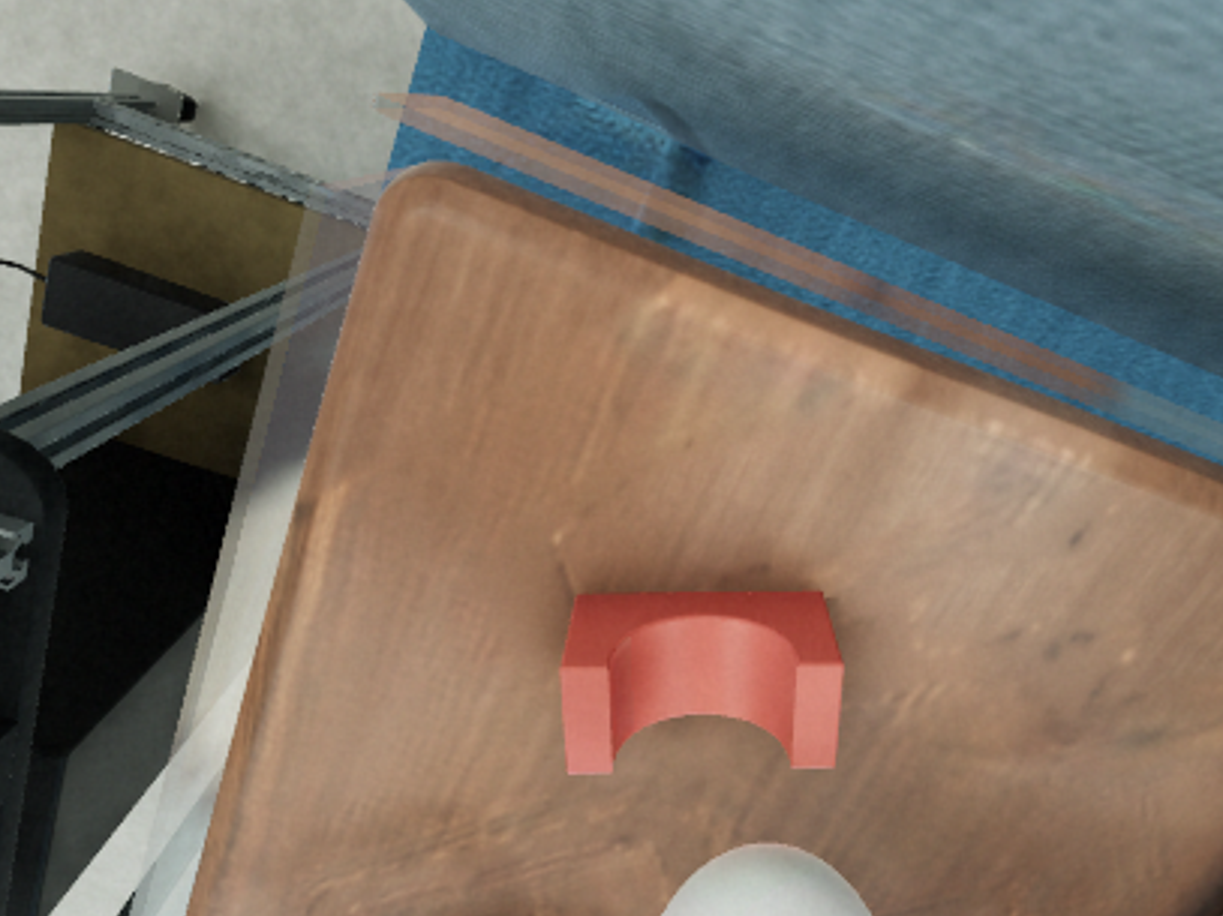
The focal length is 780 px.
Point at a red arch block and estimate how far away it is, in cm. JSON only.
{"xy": [734, 635], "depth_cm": 18.1}
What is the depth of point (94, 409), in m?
0.269
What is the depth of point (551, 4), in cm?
20.9
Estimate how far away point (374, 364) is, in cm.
16.8
